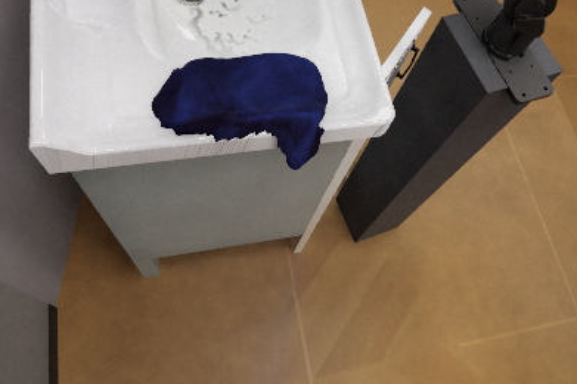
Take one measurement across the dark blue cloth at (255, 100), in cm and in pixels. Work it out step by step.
Real size ≈ 21.1 cm
Opposite edges: (170, 75), (321, 120)
Size in the image = √((321 - 170)² + (120 - 75)²) = 158 px
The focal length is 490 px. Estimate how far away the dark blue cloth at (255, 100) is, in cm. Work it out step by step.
Depth = focal length · real size / size in the image = 490 · 21.1 / 158 = 65.4 cm
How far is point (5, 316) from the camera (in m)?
0.892
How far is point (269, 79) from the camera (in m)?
0.666
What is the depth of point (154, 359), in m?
1.179
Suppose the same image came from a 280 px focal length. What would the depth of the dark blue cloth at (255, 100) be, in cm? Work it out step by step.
Depth = focal length · real size / size in the image = 280 · 21.1 / 158 = 37.4 cm
